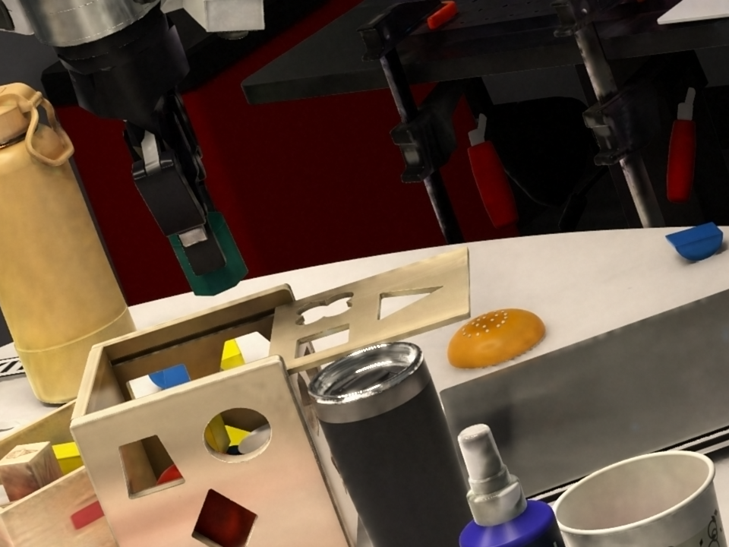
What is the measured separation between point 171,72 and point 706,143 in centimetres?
70.9

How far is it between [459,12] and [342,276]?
23.2cm

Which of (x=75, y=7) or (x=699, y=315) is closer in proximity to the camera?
(x=75, y=7)

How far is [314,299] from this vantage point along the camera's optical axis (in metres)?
2.018

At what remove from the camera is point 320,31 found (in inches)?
104.19

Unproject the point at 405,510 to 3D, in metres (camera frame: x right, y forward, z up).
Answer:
(0.024, 1.818, -0.139)

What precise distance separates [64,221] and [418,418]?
0.625 m

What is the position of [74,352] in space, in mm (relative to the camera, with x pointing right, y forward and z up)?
(-223, 2379, -60)

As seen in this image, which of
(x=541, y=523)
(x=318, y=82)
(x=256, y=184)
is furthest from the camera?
(x=256, y=184)

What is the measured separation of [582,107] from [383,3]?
0.227 m

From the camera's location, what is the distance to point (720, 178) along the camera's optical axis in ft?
8.191

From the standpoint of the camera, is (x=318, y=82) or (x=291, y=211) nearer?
(x=318, y=82)

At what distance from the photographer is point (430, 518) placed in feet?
5.976

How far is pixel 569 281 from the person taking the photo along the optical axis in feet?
7.468

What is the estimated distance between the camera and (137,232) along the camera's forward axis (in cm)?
391.9

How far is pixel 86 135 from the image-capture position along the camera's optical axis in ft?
12.782

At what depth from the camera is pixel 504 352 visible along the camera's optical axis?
2.169 m
